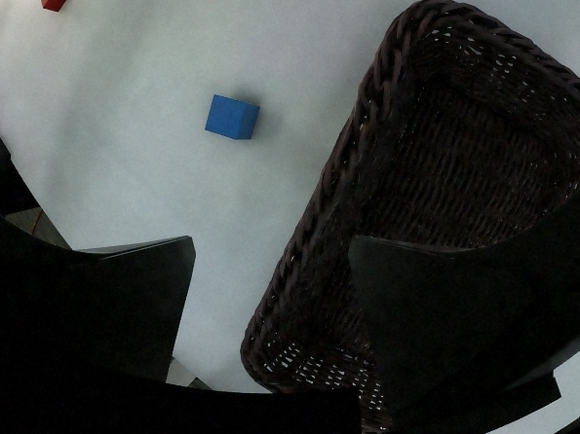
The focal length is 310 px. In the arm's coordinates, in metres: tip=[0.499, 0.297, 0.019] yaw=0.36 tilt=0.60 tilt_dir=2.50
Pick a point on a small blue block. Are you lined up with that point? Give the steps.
Small blue block: pixel (235, 124)
Spot straight below the gripper: (303, 215)
Error right in the picture ≈ -0.062 m
Error up in the picture ≈ 0.053 m
Picture right, in the arm's axes = (cos(yaw), sin(yaw)) = (cos(0.36), sin(0.36)) = (0.936, 0.352)
Picture up, in the arm's axes = (-sin(yaw), cos(yaw)) = (-0.352, 0.936)
Move = error right · picture right + error up · picture up = -0.062 · (0.936, 0.352) + 0.053 · (-0.352, 0.936) = (-0.077, 0.028) m
Goal = tip + move = (0.499, 0.297) + (-0.077, 0.028) = (0.422, 0.325) m
Length of the move = √((-0.077)² + 0.028²) = 0.082 m
Lined up (within 0.02 m)? 0.082 ≥ 0.02, so no
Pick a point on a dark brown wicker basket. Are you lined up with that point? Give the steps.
Dark brown wicker basket: pixel (298, 314)
Spot straight below the gripper: (303, 215)
Error right in the picture ≈ -0.011 m
Error up in the picture ≈ -0.096 m
Picture right, in the arm's axes = (cos(yaw), sin(yaw)) = (cos(0.36), sin(0.36)) = (0.936, 0.352)
Picture up, in the arm's axes = (-sin(yaw), cos(yaw)) = (-0.352, 0.936)
Move = error right · picture right + error up · picture up = -0.011 · (0.936, 0.352) + (-0.096) · (-0.352, 0.936) = (0.023, -0.094) m
Goal = tip + move = (0.499, 0.297) + (0.023, -0.094) = (0.522, 0.203) m
Length of the move = √(0.023² + (-0.094)²) = 0.097 m
Lined up (within 0.02 m)? 0.097 ≥ 0.02, so no
